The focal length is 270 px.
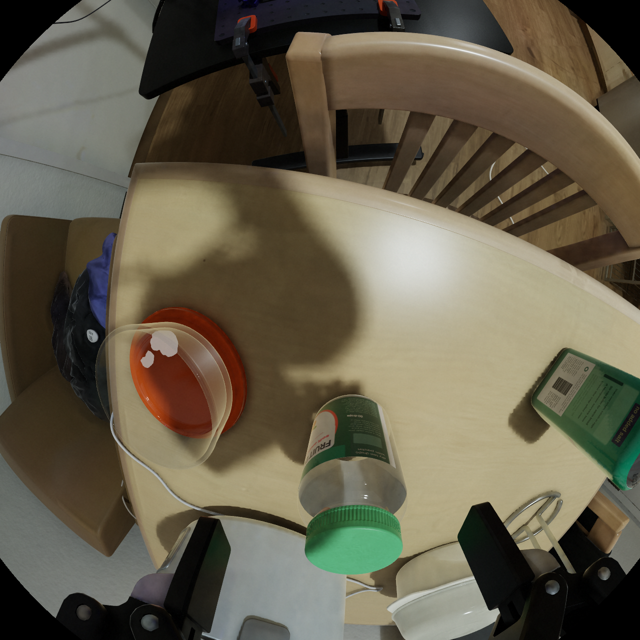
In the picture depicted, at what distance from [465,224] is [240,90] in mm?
1267

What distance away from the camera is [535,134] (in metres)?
0.158

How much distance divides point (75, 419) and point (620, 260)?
123.6 centimetres

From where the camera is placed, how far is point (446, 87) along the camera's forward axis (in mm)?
149

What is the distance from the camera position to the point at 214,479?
12.13 inches

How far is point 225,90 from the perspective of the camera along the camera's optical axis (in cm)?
90.8

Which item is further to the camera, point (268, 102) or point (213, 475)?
point (268, 102)

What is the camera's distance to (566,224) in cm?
86.8

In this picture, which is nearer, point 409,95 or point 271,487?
point 409,95

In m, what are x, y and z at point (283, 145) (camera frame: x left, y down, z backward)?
(0.147, -0.701, -0.944)

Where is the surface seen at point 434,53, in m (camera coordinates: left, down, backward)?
(-0.080, -0.188, -0.116)

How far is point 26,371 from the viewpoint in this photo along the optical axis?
0.543 meters

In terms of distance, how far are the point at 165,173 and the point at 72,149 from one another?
3.370 feet

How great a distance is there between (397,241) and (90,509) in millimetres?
793

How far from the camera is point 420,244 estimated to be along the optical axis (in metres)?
0.238

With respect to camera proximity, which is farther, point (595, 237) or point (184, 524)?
point (184, 524)

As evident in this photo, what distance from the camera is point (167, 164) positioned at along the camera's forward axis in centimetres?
24.8
